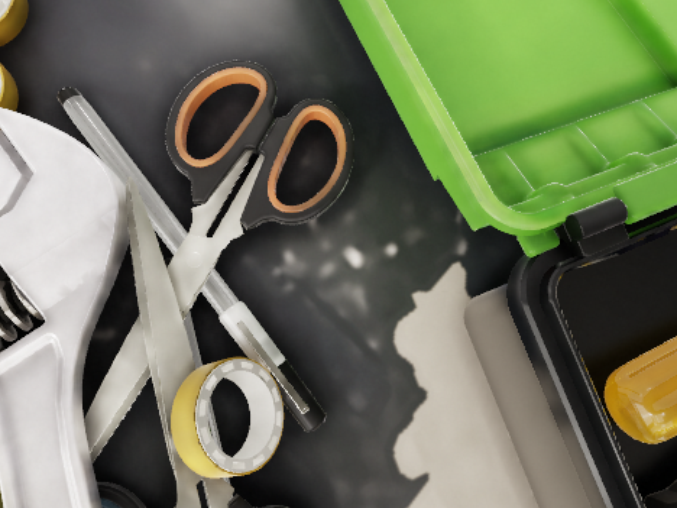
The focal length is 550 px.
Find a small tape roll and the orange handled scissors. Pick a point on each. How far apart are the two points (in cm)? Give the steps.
Small tape roll: pixel (3, 19), depth ≈ 19.3 cm
Orange handled scissors: pixel (248, 204), depth ≈ 19.3 cm
Gap in the image plane ≈ 10.7 cm
Depth gap = 19.3 - 19.3 = 0.0 cm
Total distance = √(gap in the image plane² + depth gap²) = √(10.7² + 0.0²) = 10.7 cm
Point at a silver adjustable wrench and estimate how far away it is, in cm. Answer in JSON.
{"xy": [67, 238], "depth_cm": 16.9}
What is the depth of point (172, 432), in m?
0.165
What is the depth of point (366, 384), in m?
0.204
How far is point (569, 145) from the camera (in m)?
0.187
